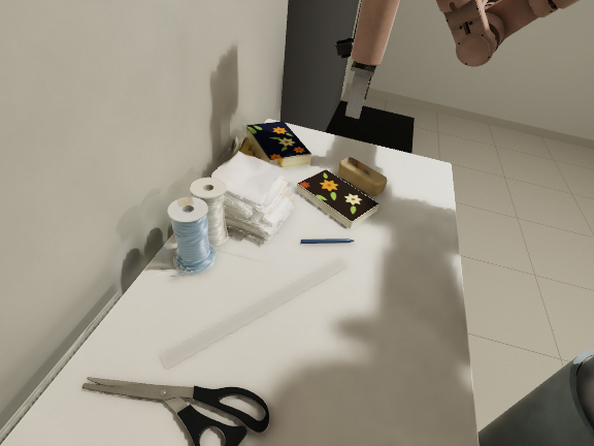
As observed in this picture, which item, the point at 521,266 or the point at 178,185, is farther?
the point at 521,266

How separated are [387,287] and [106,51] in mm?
500

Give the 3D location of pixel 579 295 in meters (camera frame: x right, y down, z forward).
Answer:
(1.342, 0.345, 1.569)

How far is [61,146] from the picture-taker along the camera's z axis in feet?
1.320

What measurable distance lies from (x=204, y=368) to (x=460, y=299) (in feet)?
1.330

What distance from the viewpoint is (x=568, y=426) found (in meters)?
0.384

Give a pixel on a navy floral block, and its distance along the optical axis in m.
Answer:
[284,145], 0.805 m

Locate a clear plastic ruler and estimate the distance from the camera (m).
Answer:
(216, 330), 0.486 m

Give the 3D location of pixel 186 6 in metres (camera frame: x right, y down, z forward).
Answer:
(-0.167, -0.329, 0.549)

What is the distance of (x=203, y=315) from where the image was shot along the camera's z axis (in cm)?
50.4

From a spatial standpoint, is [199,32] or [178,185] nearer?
[199,32]

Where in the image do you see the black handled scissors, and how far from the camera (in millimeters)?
(213,397), 415 millimeters

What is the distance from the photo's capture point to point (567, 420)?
15.19 inches

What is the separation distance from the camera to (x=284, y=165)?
780 millimetres

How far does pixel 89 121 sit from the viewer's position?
430 mm

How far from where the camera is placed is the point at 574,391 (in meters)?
0.390

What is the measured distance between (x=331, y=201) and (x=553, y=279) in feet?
5.092

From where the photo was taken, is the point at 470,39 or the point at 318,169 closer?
the point at 470,39

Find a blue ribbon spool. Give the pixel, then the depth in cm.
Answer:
(191, 245), 52.4 cm

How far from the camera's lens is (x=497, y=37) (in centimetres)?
58.4

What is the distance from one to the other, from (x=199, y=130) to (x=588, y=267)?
79.81 inches
